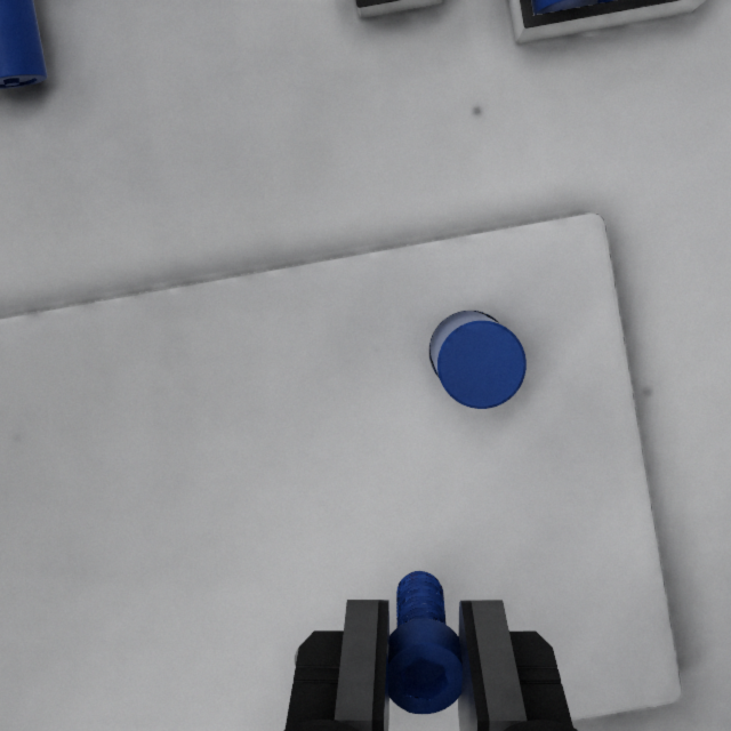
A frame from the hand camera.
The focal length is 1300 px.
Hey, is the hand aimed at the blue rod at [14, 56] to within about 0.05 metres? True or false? False
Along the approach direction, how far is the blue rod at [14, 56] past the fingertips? 0.092 metres
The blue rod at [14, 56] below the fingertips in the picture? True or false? False
